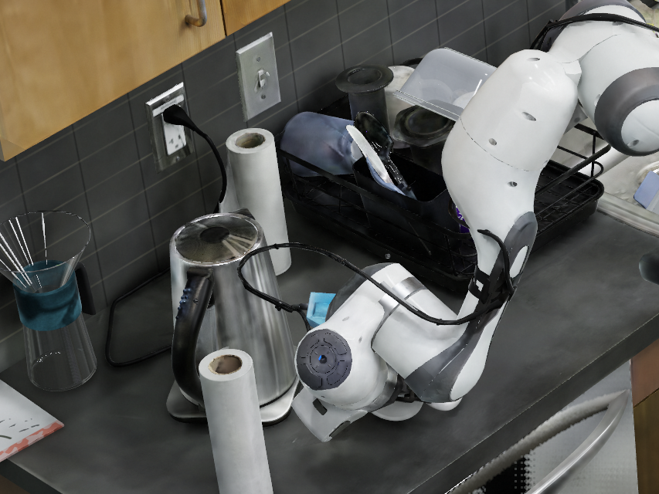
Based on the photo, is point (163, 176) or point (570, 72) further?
point (163, 176)

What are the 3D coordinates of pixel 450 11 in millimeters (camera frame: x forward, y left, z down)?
(3845, -181, -352)

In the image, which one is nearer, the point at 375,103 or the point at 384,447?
the point at 384,447

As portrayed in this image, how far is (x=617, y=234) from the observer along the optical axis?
3555 millimetres

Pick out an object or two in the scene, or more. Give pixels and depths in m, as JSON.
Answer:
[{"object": "black dish rack", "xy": [340, 181], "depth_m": 3.520}, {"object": "glass coffee maker", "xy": [46, 309], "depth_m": 3.321}, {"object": "white paper towel roll", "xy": [225, 377], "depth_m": 3.030}, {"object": "table knife", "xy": [356, 133], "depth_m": 3.437}]

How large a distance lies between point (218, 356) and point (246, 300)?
6.23 inches

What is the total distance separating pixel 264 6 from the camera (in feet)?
10.25

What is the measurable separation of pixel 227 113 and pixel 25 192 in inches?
13.92

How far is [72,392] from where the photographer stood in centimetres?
338.9

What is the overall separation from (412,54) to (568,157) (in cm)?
29.6

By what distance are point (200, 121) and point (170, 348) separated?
1.081ft

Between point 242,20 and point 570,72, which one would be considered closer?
point 570,72

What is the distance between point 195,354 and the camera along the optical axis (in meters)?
3.24

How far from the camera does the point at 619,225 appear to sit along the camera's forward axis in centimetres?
357.2

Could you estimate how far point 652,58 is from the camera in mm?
2784

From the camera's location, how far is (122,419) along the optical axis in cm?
332.8

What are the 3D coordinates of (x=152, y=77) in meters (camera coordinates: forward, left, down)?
(3.031, 0.208, -0.200)

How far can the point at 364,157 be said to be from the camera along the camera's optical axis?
3.44m
